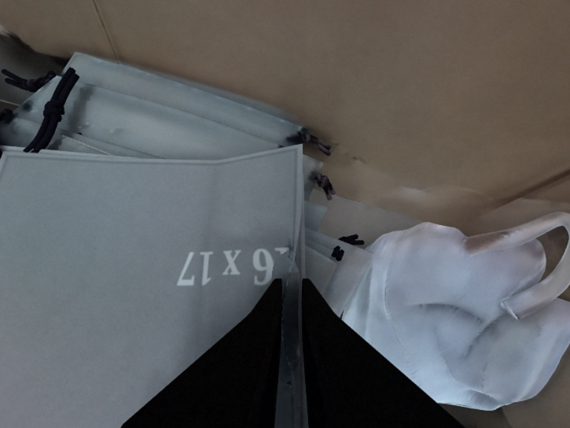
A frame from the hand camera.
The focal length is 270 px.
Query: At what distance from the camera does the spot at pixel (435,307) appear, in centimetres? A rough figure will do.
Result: 19 cm
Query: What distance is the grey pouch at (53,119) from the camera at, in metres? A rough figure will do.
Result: 0.16 m
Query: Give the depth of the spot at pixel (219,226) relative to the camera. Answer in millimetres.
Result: 142 mm
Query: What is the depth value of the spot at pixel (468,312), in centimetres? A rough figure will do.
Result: 19 cm
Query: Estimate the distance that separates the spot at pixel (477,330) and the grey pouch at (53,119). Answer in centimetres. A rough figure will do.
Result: 30 cm
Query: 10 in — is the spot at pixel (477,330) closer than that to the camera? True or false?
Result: true
